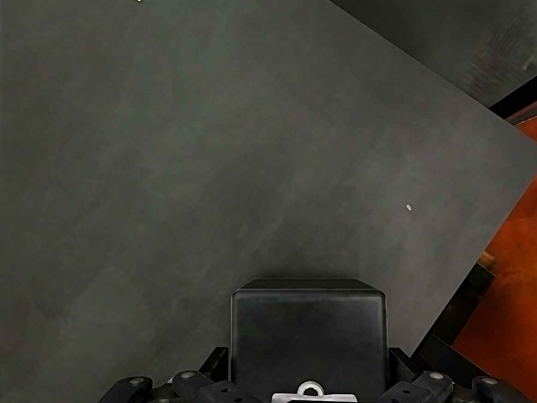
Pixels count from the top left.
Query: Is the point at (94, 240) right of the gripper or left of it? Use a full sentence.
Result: For alignment with the point at (94, 240), the direction of travel is left.
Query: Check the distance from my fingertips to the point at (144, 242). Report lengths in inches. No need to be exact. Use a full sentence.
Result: The straight-line distance between the gripper tips and the point at (144, 242) is 5 in.
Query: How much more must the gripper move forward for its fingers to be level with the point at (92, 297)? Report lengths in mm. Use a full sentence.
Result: Only counting the approach direction, the point at (92, 297) is forward of the fingertip plane by 37 mm.
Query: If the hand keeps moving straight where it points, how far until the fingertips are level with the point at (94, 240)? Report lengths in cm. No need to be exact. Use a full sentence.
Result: Along where the gripper points, the separation between its tips and the point at (94, 240) is 4 cm.
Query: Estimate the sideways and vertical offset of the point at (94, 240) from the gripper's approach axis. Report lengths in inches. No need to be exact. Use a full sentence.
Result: The gripper should go 6 in to the left and 3 in up.
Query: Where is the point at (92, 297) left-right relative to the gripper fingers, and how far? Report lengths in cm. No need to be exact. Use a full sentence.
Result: Lining my fingers up with the point at (92, 297) takes a sideways move of 15 cm to the left.
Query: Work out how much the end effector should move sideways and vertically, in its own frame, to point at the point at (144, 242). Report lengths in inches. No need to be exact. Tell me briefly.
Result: It's 5 in to the left and 3 in up.
